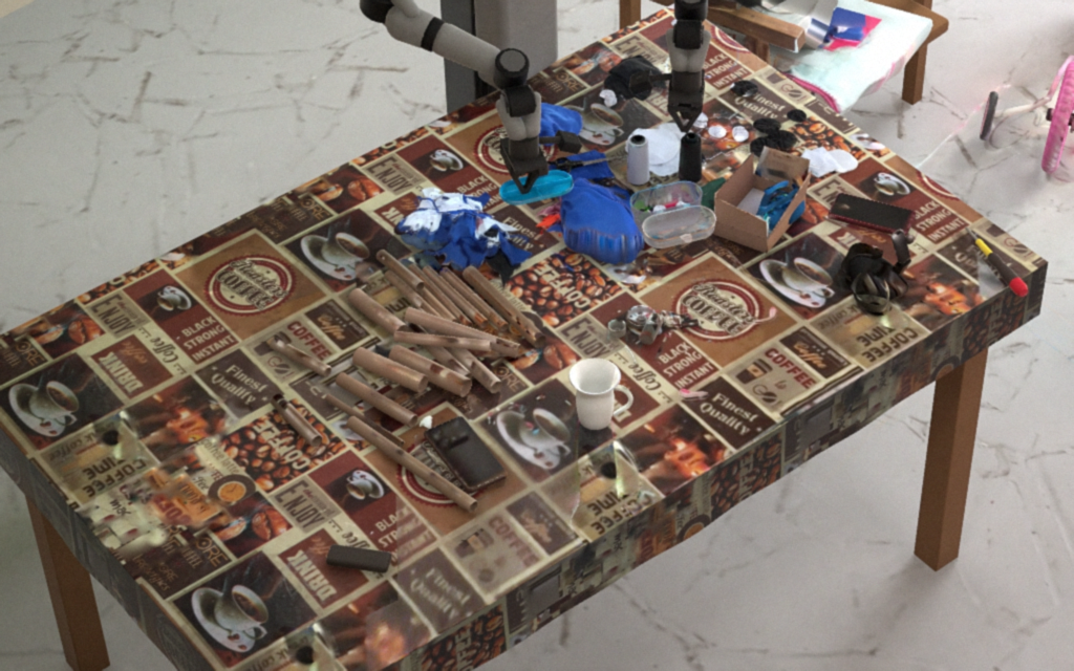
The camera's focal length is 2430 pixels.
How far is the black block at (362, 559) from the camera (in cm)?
424.3
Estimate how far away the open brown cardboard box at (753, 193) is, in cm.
479.5
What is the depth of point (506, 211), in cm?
483.1
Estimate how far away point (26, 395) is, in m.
4.486
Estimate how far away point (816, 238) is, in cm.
475.1
